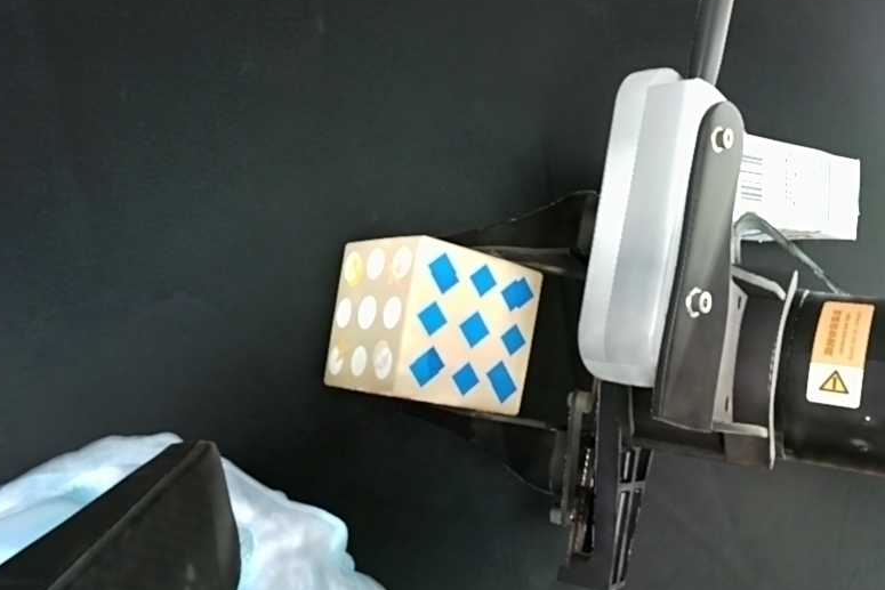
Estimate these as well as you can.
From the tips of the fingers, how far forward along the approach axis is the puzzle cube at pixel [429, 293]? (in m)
Close to 0.187 metres.
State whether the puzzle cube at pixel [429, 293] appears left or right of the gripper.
For the puzzle cube at pixel [429, 293], it's left.
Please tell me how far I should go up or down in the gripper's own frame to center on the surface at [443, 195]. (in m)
For the arm to point straight at the surface at [443, 195], its up/down shift in the end effector's frame is 0.050 metres down.
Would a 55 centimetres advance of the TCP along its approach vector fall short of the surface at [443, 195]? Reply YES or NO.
NO
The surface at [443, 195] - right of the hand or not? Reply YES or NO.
NO
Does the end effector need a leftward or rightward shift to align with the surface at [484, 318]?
I'm going with left.
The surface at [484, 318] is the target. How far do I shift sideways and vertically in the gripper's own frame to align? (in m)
The in-plane displacement from the gripper axis to the surface at [484, 318] amounts to 0.030 metres left and 0.073 metres down.
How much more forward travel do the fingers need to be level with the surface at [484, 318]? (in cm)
19.7 centimetres or so.
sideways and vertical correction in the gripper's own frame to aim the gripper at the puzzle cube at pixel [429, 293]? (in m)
Move the gripper 0.048 metres left and 0.058 metres down.
